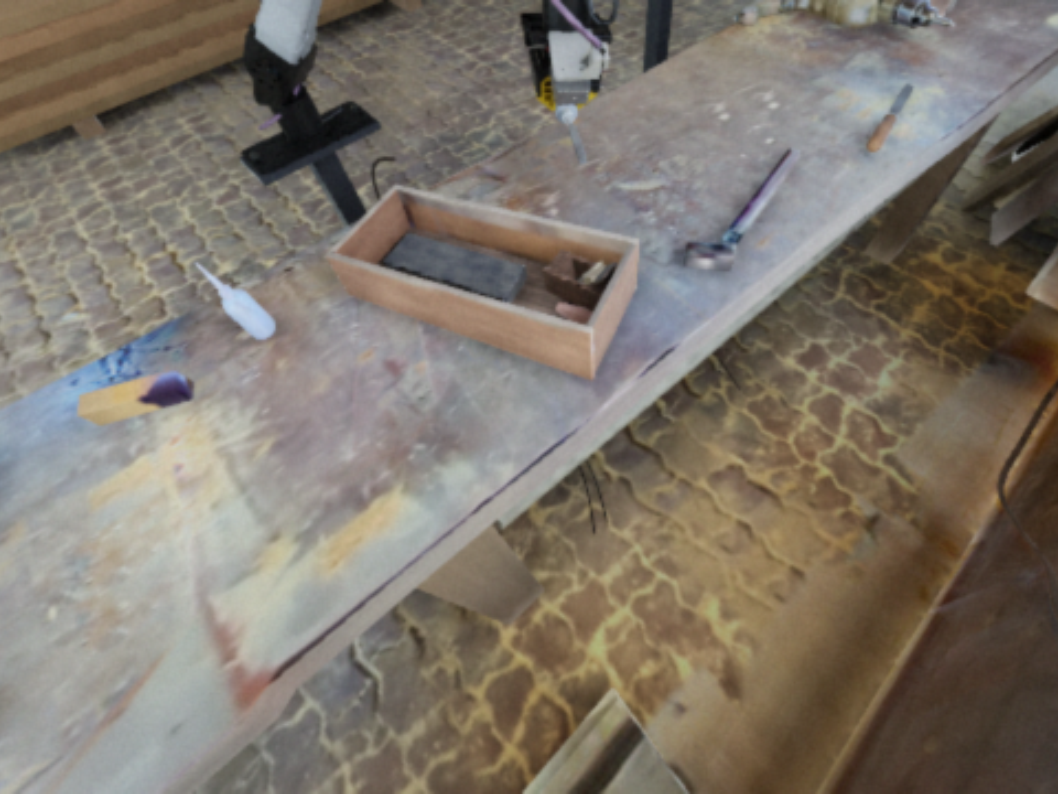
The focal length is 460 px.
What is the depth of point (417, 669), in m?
0.985
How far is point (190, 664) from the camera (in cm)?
39.2
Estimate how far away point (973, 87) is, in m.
0.777
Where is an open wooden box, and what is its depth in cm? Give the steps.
Location: (428, 212)
Edge pixels: (459, 334), (503, 209)
Span in pixels = sqrt((503 - 459)^2 + (334 - 209)^2) = 133 px
Real span: about 16.2 cm
Depth = focal length * real span / span in pixels = 460 * 16.2 / 133 = 56.0 cm
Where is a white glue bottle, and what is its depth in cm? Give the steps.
Location: (245, 314)
Edge pixels: (233, 298), (271, 336)
Span in pixels = sqrt((271 - 233)^2 + (336 - 298)^2) = 54 px
Real span: about 5.9 cm
Depth = focal length * real span / span in pixels = 460 * 5.9 / 54 = 50.3 cm
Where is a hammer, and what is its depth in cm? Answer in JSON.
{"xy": [710, 256], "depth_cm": 57.1}
